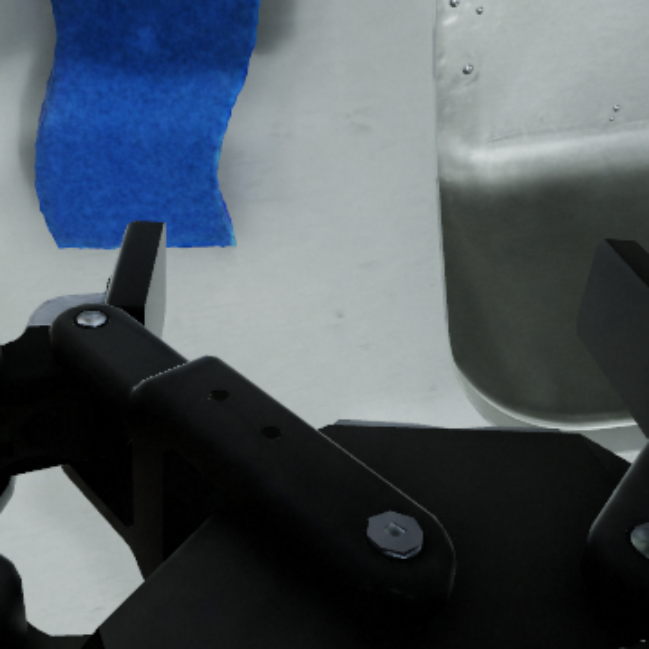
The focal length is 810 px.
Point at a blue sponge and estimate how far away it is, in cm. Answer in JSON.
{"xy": [174, 0], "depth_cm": 25.0}
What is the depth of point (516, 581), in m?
0.08
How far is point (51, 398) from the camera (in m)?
0.12
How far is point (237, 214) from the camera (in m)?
0.32
